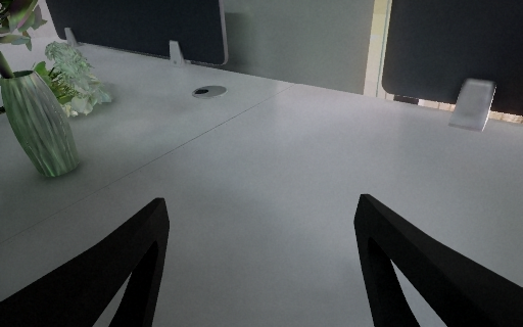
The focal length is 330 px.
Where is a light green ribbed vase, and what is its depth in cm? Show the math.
Location: (52, 134)
Edge pixels: (16, 71), (62, 174)
Apparent size = √((62 - 16)² + (174 - 71)²) = 113 px
True size ≈ 12.8 cm
Depth = focal length · true size / apparent size = 330 · 12.8 / 113 = 37.4 cm
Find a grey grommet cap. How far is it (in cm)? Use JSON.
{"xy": [211, 90], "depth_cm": 64.7}
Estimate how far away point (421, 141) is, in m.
0.435
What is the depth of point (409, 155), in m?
0.407
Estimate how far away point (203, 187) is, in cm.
37.5
